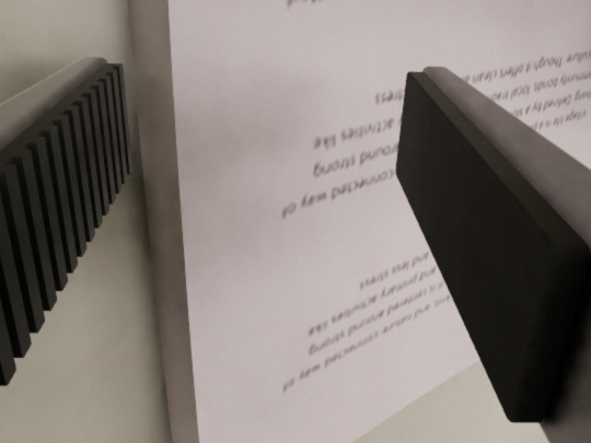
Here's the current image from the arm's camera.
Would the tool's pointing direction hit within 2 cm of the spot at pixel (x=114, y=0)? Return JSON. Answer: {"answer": false}
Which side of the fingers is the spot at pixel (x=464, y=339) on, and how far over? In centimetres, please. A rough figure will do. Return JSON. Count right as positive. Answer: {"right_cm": 8}
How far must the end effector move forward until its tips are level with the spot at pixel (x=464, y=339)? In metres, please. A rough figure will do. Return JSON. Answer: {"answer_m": 0.09}
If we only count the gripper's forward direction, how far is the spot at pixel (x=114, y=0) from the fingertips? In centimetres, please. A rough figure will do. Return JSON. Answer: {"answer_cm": 3}
